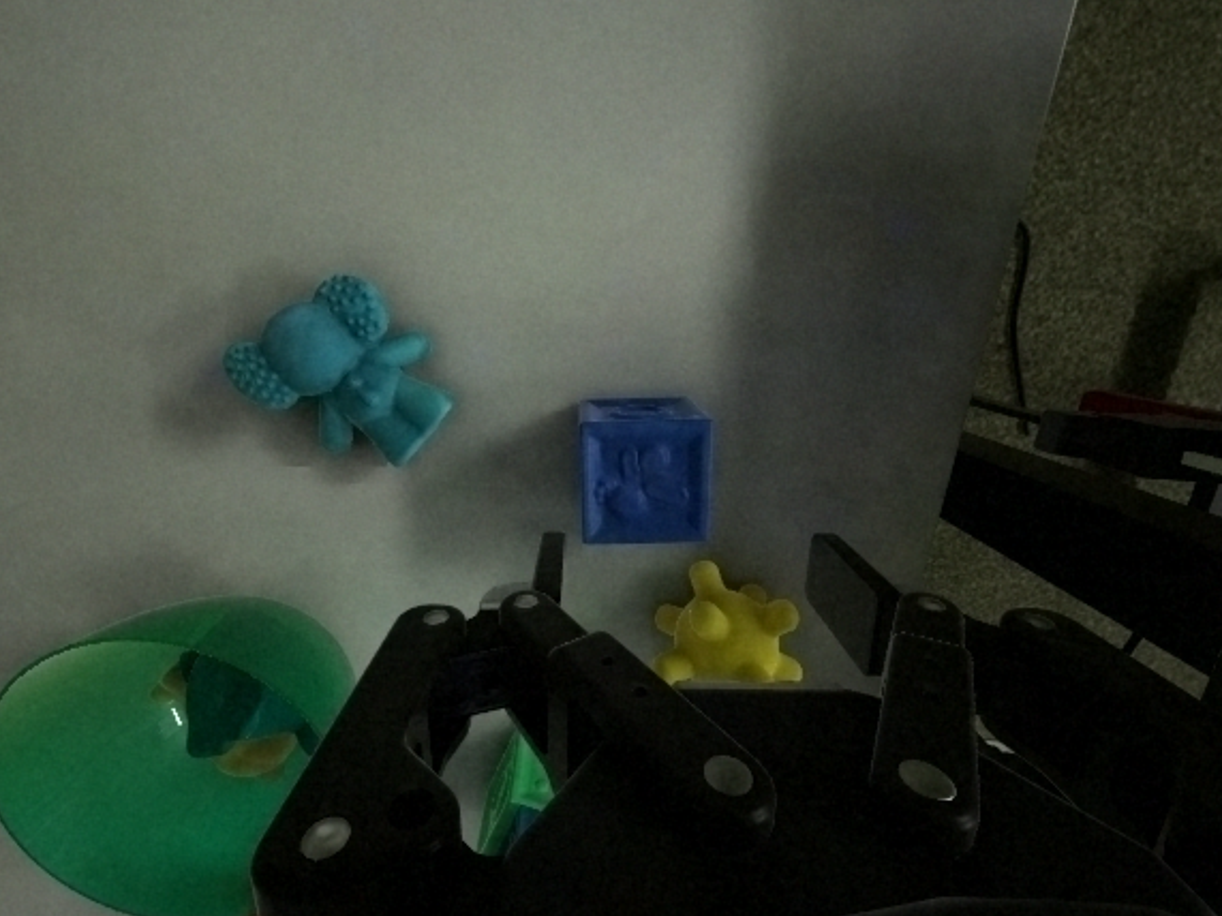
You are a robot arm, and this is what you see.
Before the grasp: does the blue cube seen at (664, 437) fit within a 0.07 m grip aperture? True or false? true
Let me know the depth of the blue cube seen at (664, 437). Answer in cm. The camera is separated from the blue cube seen at (664, 437) by 22.2 cm.
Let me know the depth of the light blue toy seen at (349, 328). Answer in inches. The light blue toy seen at (349, 328) has a depth from the camera of 9.2 in.
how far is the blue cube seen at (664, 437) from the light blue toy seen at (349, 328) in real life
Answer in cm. The 3D distance between the light blue toy seen at (349, 328) and the blue cube seen at (664, 437) comes to 14.0 cm.
